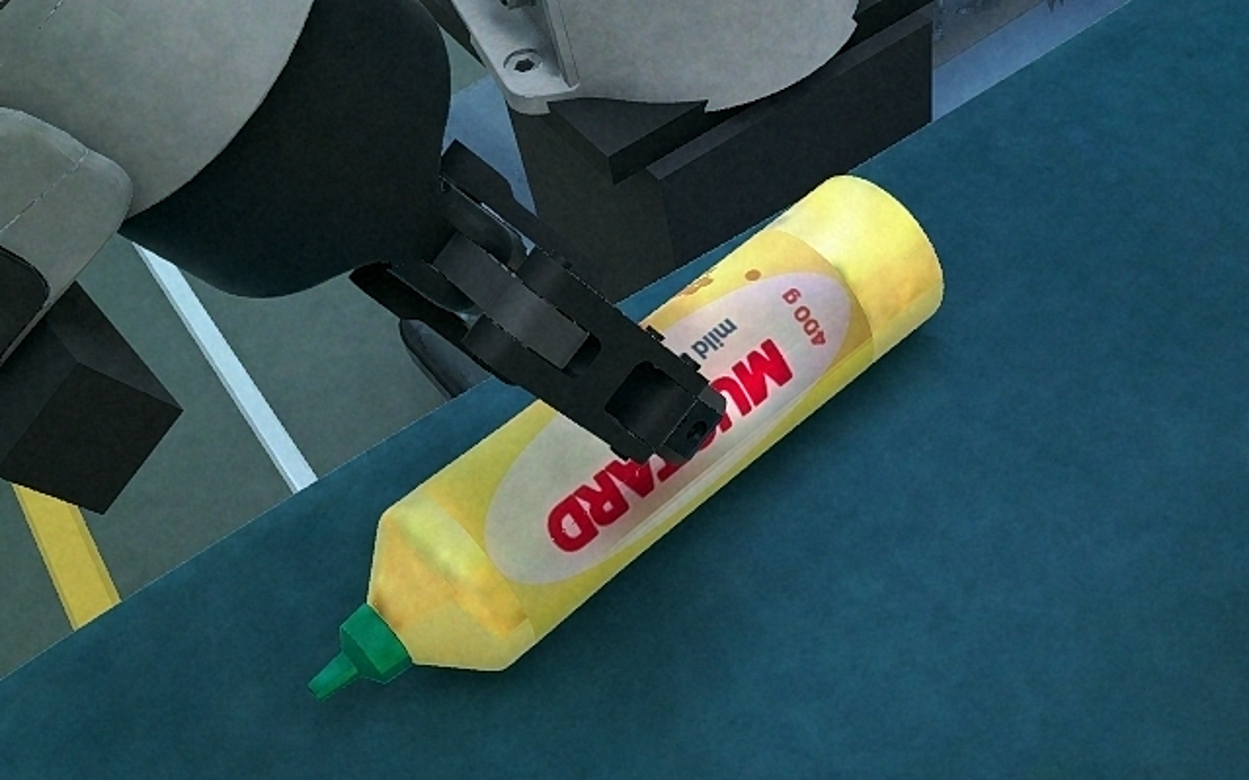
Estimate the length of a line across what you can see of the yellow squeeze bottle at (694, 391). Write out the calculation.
True size ≈ 20.6 cm
Edge pixels: (392, 631), (914, 218)
Apparent size = sqrt((914 - 392)^2 + (631 - 218)^2) = 666 px
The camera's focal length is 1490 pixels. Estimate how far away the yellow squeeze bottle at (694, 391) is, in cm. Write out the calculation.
Distance = focal length * true size / apparent size = 1490 * 20.6 / 666 = 46.1 cm
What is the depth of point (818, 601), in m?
0.451
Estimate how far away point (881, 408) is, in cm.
49.4
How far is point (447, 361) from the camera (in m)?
1.257
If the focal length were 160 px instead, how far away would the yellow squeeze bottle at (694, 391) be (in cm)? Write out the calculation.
Distance = focal length * true size / apparent size = 160 * 20.6 / 666 = 4.9 cm
